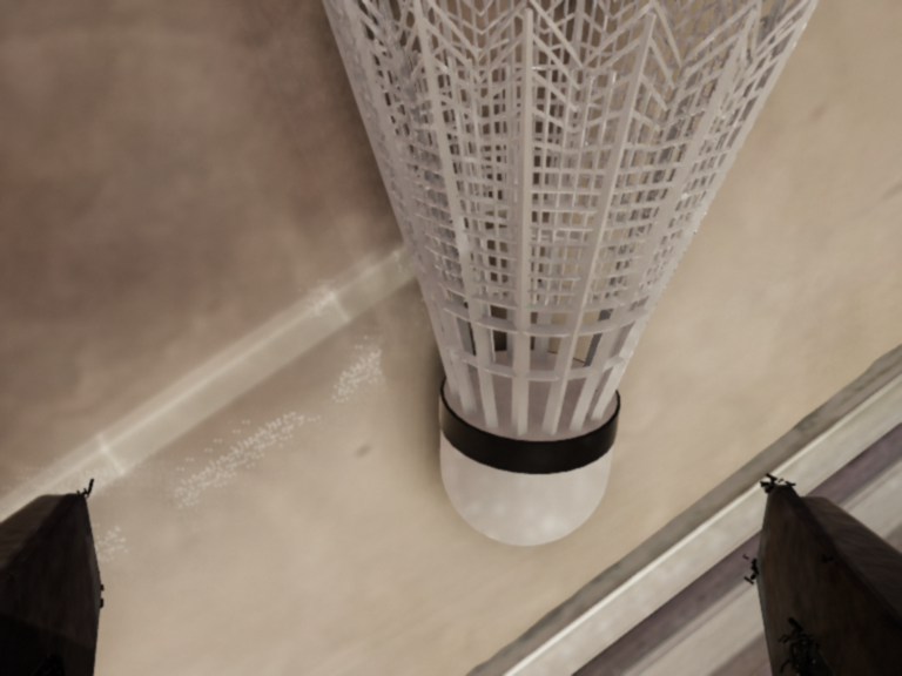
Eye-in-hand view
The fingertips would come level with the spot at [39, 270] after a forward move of 43 millimetres.
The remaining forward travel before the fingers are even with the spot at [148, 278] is 47 millimetres.
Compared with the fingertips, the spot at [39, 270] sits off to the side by 54 millimetres left.
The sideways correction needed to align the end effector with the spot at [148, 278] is 41 millimetres left.
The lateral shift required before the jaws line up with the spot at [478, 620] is 6 millimetres right.
